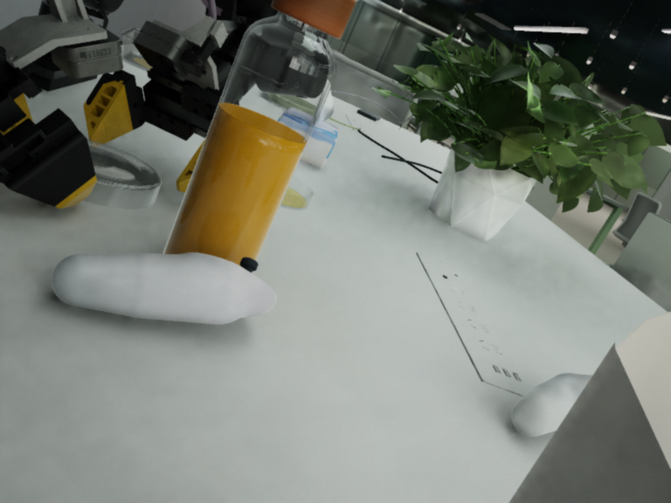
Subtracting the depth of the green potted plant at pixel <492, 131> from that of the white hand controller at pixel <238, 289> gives -46.1 cm.
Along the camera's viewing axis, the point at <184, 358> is 33.6 cm out.
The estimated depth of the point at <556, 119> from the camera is 83.2 cm.
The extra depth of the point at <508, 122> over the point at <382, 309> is 35.3 cm.
